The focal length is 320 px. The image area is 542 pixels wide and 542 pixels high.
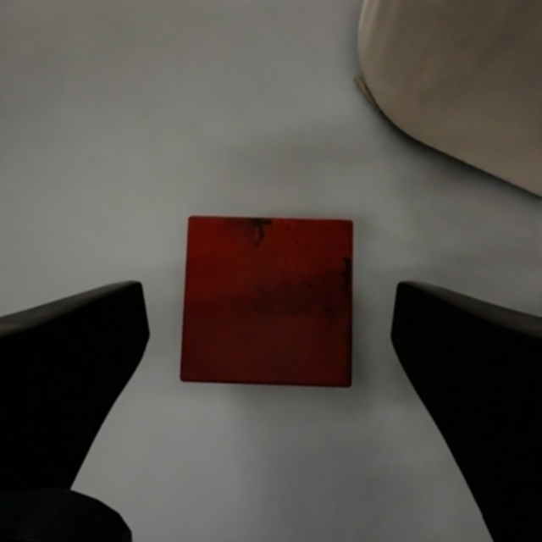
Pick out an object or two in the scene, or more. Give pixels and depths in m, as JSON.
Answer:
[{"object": "red block", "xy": [252, 267], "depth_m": 0.094}]

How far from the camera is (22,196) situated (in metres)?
0.15

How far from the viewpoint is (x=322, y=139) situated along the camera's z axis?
147 mm

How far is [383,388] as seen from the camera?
13.8 centimetres

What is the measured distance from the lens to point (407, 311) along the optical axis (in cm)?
9.1

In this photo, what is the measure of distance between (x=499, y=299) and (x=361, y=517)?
0.11 m

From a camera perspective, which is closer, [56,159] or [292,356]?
[292,356]

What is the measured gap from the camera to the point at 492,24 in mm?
82

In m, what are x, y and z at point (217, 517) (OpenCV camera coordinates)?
(-0.023, 0.104, 0.134)

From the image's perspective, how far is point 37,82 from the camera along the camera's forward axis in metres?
0.15

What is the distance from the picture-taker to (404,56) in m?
0.11

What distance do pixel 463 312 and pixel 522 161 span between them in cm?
9.3

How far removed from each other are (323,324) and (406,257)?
0.07 meters

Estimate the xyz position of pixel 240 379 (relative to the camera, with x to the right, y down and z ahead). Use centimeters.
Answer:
(-0.9, 3.1, 9.1)

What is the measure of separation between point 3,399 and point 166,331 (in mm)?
92

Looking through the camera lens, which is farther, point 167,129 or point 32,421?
point 167,129

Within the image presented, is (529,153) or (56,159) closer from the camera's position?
(529,153)

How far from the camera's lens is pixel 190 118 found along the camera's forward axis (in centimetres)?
14.9
